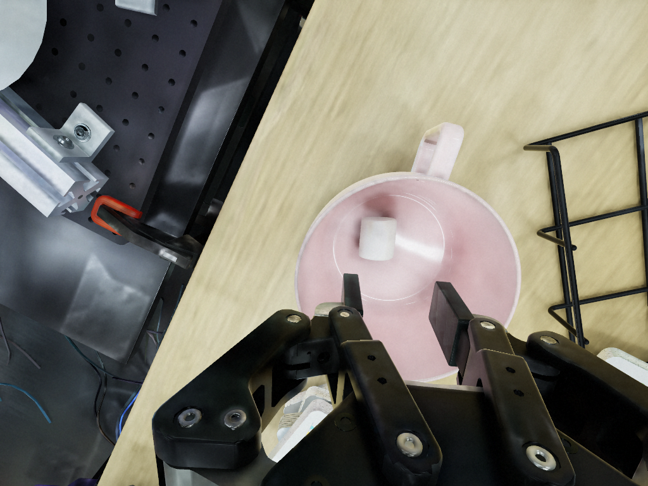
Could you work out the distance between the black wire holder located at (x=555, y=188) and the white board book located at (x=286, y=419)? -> Roughly 11 inches
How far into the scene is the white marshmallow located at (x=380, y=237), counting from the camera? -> Roughly 10 inches
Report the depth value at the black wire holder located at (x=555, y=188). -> Roughly 10 inches
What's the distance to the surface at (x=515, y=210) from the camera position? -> Roughly 10 inches
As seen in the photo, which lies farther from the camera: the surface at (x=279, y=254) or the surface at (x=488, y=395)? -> The surface at (x=279, y=254)
